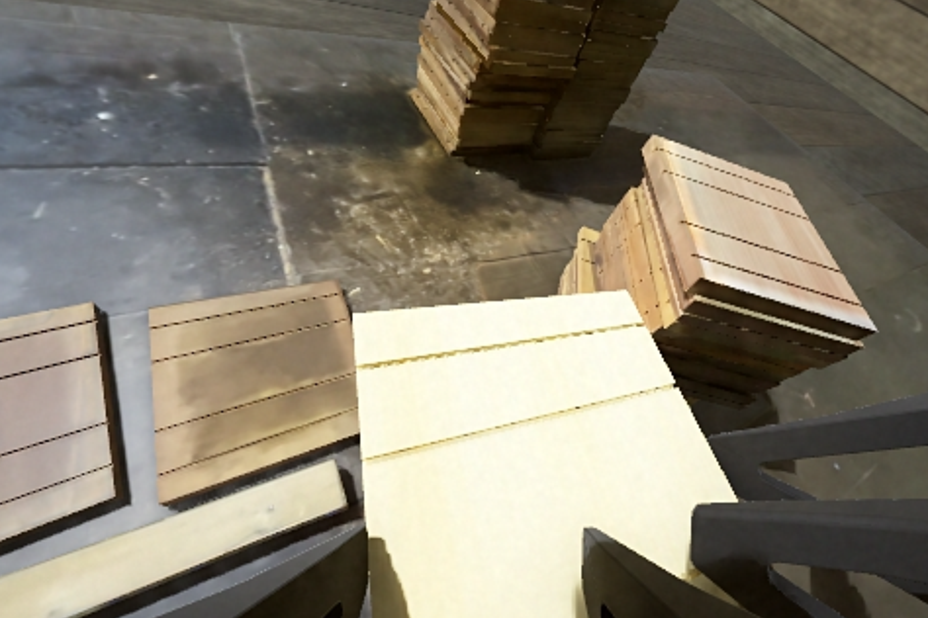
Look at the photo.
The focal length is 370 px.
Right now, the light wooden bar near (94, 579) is 23 cm from the gripper tips.
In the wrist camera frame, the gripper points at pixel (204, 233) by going up.
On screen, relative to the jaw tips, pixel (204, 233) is higher.
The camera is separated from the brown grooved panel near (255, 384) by 26 cm.
